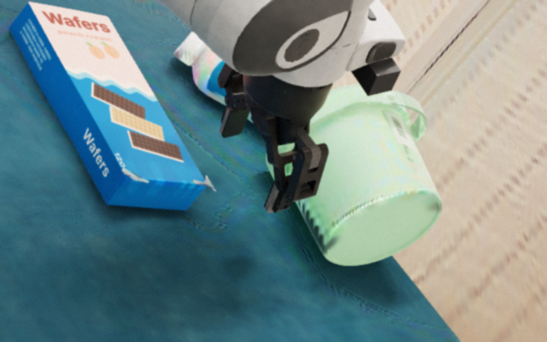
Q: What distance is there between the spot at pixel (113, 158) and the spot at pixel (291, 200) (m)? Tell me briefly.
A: Looks like 0.158 m.
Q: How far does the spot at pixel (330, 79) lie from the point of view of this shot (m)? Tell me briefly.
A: The camera is 1.087 m from the spot at pixel (330, 79).
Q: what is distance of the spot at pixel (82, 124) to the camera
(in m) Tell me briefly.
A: 1.167 m, roughly.
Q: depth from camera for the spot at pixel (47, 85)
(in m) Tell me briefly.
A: 1.199 m.
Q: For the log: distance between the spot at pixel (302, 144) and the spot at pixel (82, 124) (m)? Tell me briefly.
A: I'd say 0.195 m.
